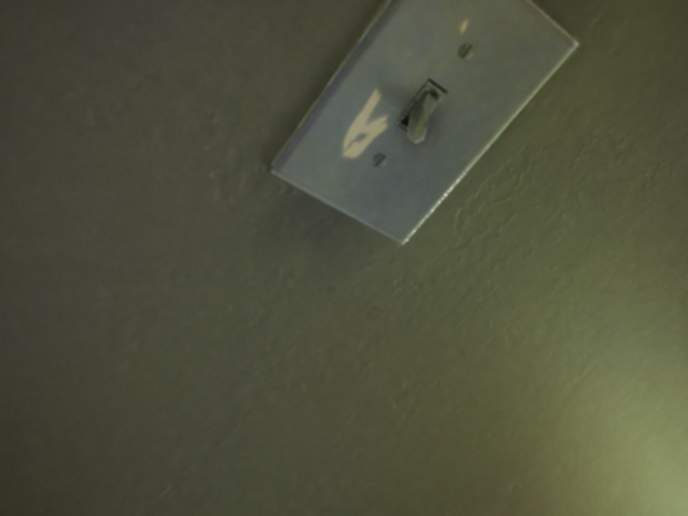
Distance to the point at (619, 255) exceeds distance to the light switch toggle at (414, 122) by how much in centimeters? -> 8.0
What distance is the light switch plate at (402, 58) from the camera at in centimeters? -> 29.7
Please verify whether the lens is less than 53cm from the point at (648, 245). -> yep
depth of the point at (284, 95)
(Unit: centimeters) -> 30.2
Is the point at (202, 403) less than 98cm away from where the picture was taken? -> yep
Distance of the point at (166, 158) from camera < 80cm? -> yep
